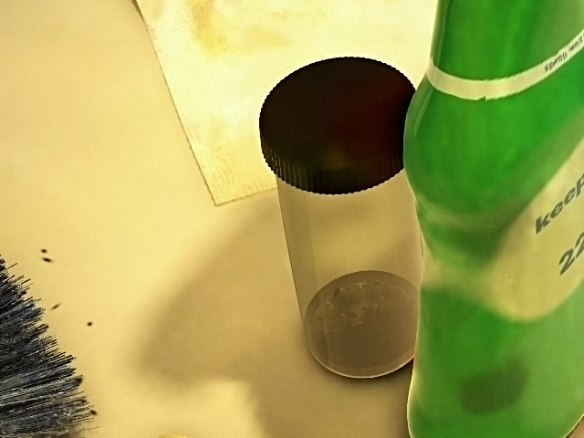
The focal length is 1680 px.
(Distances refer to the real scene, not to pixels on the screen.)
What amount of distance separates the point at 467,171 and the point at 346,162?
57 mm

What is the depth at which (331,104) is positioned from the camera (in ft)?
1.678

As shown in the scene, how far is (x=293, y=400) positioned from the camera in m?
0.574

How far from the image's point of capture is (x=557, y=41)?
1.463ft

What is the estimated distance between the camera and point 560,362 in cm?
52.1

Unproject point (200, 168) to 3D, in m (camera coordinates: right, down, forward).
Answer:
(-0.036, -0.020, 0.654)

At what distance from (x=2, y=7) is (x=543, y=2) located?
14.24 inches

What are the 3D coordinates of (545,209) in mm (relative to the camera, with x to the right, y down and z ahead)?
(71, -3, 473)

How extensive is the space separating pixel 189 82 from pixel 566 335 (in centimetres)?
23.1

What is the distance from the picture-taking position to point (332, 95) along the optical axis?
1.687 feet

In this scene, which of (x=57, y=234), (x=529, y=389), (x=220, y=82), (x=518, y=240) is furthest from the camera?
(x=220, y=82)

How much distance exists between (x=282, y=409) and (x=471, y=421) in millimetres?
77

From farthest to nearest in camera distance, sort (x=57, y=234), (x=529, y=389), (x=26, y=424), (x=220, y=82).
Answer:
(x=220, y=82)
(x=57, y=234)
(x=26, y=424)
(x=529, y=389)

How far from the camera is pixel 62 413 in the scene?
55.5cm

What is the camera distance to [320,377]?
57.9cm

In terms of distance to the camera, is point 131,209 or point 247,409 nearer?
point 247,409

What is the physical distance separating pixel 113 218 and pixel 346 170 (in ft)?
0.561

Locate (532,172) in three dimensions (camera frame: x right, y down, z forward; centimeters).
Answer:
(6.5, -1.2, 45.4)

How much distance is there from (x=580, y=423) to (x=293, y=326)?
0.355ft

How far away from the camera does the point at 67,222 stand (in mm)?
643

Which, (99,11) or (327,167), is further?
(99,11)

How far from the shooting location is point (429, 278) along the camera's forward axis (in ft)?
1.645

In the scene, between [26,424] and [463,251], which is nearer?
[463,251]
